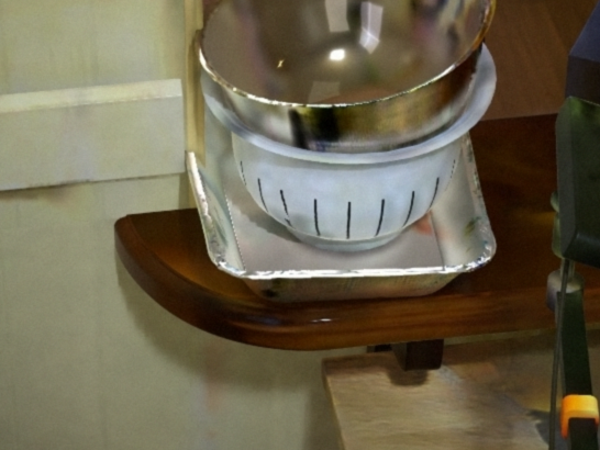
- Is the camera closer to the white bowl seen at x=375, y=202 than to the spot at pixel x=226, y=423? Return a boolean.
- True
- Less than 1 m from the camera: is that where the spot at pixel x=329, y=231 is? Return a boolean.
- False
- Distance of the spot at pixel x=442, y=227 from the lens? No need to be exact.
- About 2.2 m.
- Between the white bowl seen at x=375, y=202 and the spot at pixel x=191, y=217, how far is it? No need to be exact.
- About 0.2 m.
